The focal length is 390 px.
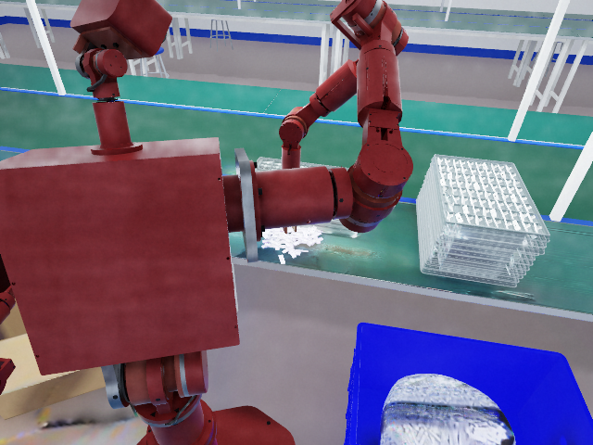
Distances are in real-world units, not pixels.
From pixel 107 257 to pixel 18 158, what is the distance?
0.585 feet

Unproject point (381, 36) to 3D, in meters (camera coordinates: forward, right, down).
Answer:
(0.691, 0.151, -0.332)

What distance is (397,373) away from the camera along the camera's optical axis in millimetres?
1551

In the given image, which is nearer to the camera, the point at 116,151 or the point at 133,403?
the point at 116,151

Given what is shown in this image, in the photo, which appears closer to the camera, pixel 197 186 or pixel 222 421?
pixel 197 186

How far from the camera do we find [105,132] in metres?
0.525

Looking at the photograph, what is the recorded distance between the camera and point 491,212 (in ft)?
3.314

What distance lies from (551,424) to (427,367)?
0.429 m

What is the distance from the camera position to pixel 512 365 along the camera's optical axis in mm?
1411

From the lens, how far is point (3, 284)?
0.530m

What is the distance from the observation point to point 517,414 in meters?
1.564

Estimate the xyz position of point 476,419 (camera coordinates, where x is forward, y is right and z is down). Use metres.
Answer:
(1.215, 0.566, 0.618)

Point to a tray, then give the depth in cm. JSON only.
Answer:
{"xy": [457, 257], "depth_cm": 102.1}

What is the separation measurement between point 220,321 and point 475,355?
118.2cm

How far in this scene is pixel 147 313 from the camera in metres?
0.556

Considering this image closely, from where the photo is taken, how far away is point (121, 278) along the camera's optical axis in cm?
53.1

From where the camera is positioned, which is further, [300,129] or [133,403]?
[300,129]

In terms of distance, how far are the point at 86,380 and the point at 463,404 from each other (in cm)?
143.1
